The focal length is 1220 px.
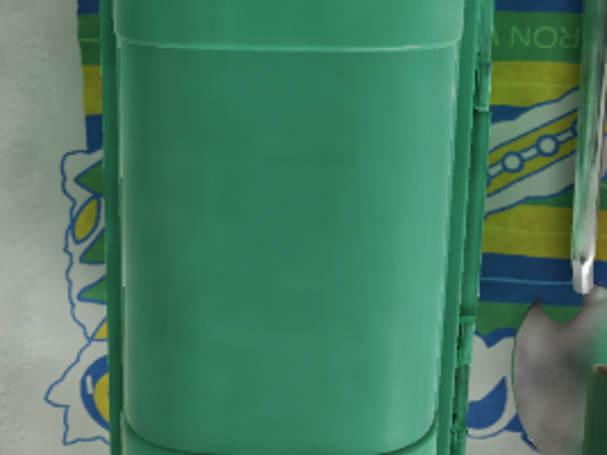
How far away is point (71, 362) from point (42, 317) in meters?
0.016

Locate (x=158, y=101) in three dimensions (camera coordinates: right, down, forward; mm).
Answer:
(-27, -23, 227)

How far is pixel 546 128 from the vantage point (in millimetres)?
321

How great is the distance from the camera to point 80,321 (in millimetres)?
344

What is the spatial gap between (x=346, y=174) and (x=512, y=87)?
0.350 feet

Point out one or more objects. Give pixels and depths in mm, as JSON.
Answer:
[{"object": "green storage box", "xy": [308, 249], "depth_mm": 232}, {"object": "metal spoon", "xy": [542, 399], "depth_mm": 335}]

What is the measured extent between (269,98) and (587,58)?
117 millimetres

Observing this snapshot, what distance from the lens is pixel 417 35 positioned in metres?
0.224

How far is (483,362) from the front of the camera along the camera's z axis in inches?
13.46

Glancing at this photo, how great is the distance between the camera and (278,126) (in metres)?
0.226

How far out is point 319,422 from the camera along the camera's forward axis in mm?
242

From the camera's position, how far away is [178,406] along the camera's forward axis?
0.243m

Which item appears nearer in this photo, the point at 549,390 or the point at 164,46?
the point at 164,46

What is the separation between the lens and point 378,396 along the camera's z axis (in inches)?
9.56

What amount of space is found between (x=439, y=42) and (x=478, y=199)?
0.172 feet

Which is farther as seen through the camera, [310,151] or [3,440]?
[3,440]

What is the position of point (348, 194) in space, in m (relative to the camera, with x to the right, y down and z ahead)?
(0.009, -0.006, 0.229)
